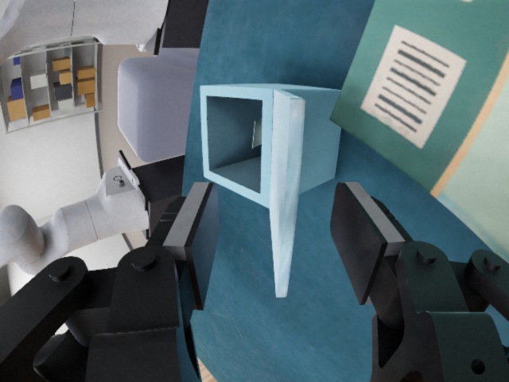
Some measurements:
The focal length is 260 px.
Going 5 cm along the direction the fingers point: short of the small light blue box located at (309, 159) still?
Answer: Yes.
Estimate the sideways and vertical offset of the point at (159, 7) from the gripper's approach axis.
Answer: 15.0 cm left, 15.5 cm up.
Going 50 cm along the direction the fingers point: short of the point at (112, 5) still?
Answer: No.
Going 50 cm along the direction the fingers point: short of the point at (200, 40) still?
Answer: No.
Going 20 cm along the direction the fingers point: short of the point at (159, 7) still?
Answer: Yes.
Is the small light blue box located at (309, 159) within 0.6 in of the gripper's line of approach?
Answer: No.
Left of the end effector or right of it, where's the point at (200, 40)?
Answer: Left.
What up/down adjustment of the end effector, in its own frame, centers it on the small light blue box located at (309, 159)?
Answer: 1.1 cm down.
